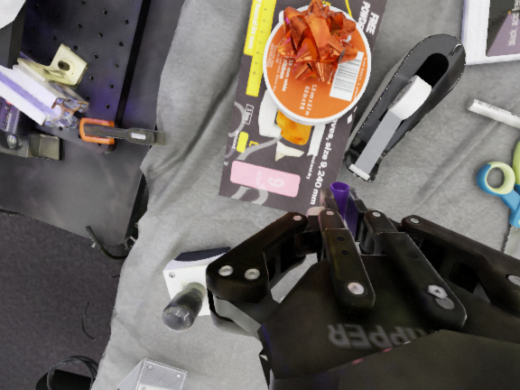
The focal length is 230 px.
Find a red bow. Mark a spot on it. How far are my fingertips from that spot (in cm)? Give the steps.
Where the fingertips would meet: at (337, 200), depth ~ 17.0 cm
Red bow: at (314, 32), depth ~ 17.5 cm
Ahead = object depth - fingertip depth = 17.5 - 17.0 = 0.5 cm
Right of the fingertips ~ -1.6 cm
Down from the fingertips ~ -12.9 cm
Distance = sqrt(ahead**2 + right**2 + down**2) = sqrt(0.5**2 + (-1.6)**2 + (-12.9)**2) = 13.0 cm
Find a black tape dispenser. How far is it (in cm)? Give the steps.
Pixel: (424, 70)
Edge pixels: (380, 84), (421, 120)
Size in pixels = sqrt((421 - 380)**2 + (120 - 84)**2) = 55 px
Actual size ~ 6.4 cm
Distance = focal length * actual size / size in pixels = 230 * 6.4 / 55 = 26.8 cm
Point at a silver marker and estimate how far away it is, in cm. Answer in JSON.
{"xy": [496, 114], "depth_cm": 28.3}
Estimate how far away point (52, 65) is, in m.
0.275
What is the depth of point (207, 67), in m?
0.270
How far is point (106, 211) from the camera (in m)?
0.334
